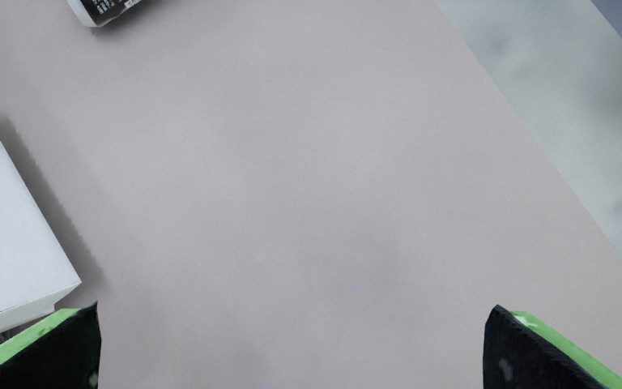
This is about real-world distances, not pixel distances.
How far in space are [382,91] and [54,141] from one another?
20.6 centimetres

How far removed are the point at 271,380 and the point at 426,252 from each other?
115mm

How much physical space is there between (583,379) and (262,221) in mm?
209

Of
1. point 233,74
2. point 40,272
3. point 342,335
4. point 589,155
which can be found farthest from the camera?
point 589,155

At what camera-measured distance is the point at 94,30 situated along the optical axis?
27.9cm

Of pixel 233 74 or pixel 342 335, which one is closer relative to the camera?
pixel 342 335

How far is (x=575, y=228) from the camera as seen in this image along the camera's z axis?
0.267m

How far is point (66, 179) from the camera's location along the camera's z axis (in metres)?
0.257

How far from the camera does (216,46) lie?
11.07 inches

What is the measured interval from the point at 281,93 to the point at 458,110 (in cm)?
11.5

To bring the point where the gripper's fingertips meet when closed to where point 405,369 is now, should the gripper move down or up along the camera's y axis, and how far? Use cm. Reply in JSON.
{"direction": "down", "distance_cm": 6.4}

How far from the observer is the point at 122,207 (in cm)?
25.5

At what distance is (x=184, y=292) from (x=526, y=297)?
20.0 cm

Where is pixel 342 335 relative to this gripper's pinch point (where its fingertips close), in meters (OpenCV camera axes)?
(0.022, 0.045, 0.141)

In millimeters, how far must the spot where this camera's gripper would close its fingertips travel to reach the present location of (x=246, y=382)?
153

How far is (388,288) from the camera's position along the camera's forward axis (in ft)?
0.832

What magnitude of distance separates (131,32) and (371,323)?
0.236 m

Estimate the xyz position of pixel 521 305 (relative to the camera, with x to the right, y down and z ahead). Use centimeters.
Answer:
(12.5, 6.6, 25.5)

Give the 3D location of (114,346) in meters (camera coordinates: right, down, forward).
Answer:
(-0.109, 0.084, 0.239)

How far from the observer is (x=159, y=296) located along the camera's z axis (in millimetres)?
246

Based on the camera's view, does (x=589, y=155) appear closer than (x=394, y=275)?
No

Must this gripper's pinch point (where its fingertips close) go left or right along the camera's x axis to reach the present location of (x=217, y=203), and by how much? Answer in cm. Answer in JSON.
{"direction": "left", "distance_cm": 5.2}

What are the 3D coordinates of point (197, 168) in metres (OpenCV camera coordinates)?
(-0.069, -0.016, 0.263)

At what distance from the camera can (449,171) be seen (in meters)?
0.271

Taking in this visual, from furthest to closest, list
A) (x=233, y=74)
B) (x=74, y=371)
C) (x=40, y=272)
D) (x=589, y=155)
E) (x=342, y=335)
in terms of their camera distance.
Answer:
1. (x=589, y=155)
2. (x=233, y=74)
3. (x=342, y=335)
4. (x=40, y=272)
5. (x=74, y=371)

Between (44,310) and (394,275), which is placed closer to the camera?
(44,310)

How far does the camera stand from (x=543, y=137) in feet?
4.095
